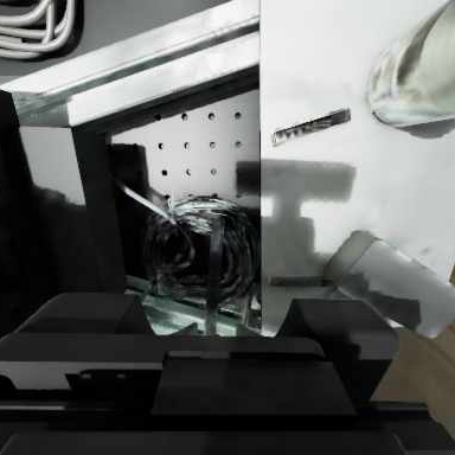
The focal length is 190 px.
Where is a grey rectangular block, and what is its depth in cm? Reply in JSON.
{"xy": [403, 293], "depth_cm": 16.7}
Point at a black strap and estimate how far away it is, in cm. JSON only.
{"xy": [211, 295], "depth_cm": 20.4}
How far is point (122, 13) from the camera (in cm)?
16.8
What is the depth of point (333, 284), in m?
0.194
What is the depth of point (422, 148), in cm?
15.8
